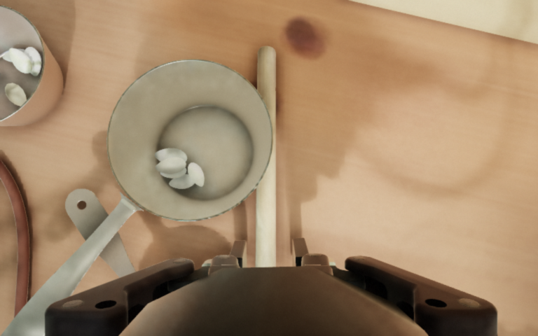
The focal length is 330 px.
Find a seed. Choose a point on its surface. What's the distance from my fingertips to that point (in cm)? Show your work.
Where the fingertips would meet: at (270, 259), depth ≈ 19.3 cm
Seed: at (195, 168), depth ≈ 20.3 cm
Forward = object depth - fingertip depth = 20.3 - 19.3 = 1.0 cm
Right of the fingertips ≈ -4.6 cm
Down from the fingertips ≈ -5.3 cm
Distance = √(forward² + right² + down²) = √(1.0² + (-4.6)² + (-5.3)²) = 7.1 cm
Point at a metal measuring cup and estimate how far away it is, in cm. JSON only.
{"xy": [212, 138], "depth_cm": 21.0}
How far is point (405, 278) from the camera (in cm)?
12.0
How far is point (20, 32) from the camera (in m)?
0.204
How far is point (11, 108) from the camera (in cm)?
21.2
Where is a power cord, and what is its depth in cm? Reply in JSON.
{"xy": [24, 254], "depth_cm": 19.6}
